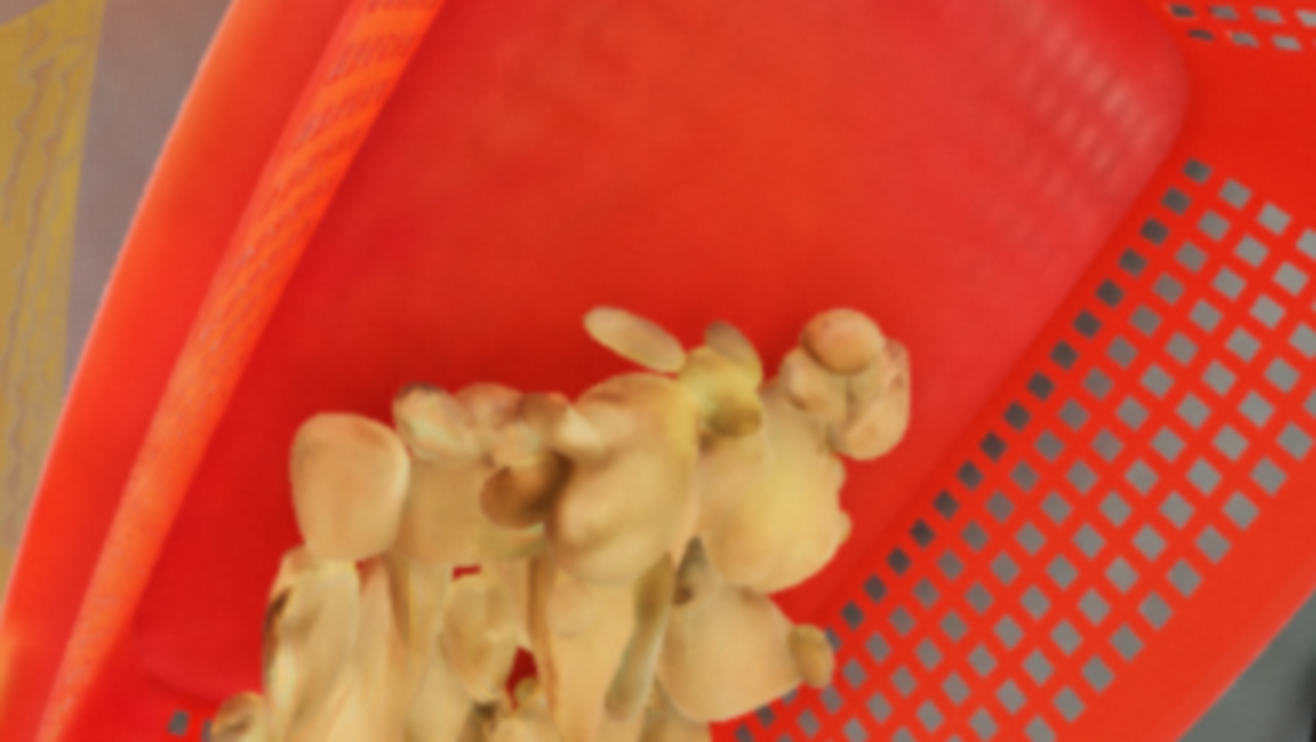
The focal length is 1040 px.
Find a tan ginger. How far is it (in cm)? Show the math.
Position in the image: (350, 501)
Edges: (419, 382), (419, 563)
Apparent span = 563 - 382 = 181 px
Real span ≈ 3.7 cm
Distance = focal length · real span / apparent span = 1040 · 3.7 / 181 = 21.3 cm
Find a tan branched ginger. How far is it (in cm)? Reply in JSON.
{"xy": [602, 444], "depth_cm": 20.3}
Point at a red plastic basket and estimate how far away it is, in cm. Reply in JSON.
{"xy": [619, 75], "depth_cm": 20.0}
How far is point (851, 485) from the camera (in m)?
0.275
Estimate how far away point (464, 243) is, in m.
0.214
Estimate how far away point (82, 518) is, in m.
0.122
